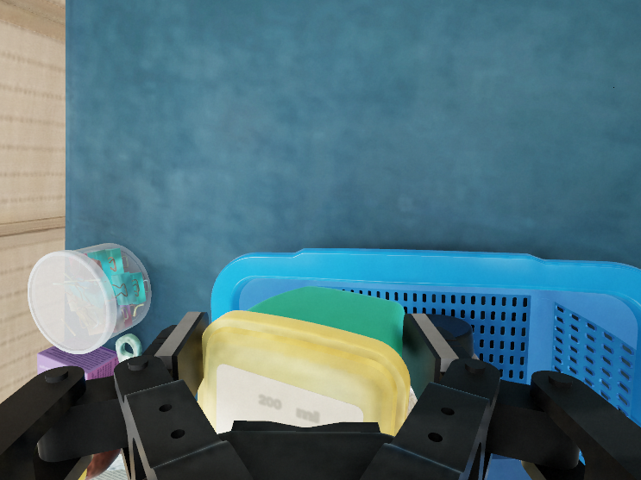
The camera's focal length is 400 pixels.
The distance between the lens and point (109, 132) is 40.0 centimeters.
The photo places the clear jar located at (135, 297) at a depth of 39.5 centimeters.
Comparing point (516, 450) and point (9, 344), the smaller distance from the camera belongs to point (516, 450).
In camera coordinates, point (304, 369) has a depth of 12.3 centimeters.
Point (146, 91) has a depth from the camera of 38.2 centimeters.
